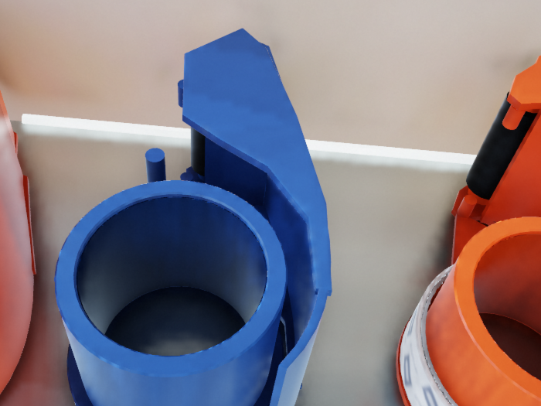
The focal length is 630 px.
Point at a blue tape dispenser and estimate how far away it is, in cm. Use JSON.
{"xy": [182, 233], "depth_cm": 24.1}
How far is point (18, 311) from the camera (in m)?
0.24
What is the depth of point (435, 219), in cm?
30.5
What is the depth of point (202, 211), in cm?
22.9
